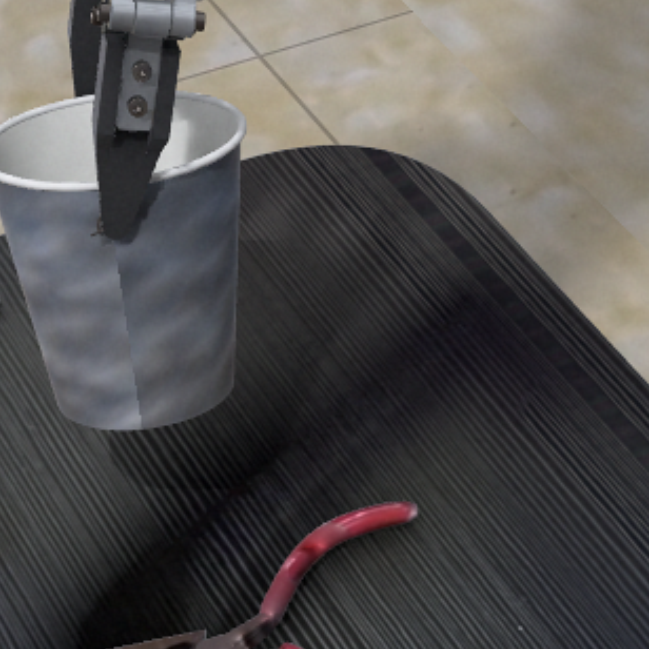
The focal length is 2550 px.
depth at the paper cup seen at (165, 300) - 73.4 centimeters
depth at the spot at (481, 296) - 89.2 centimeters
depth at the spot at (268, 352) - 86.9 centimeters
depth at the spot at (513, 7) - 149.3 centimeters
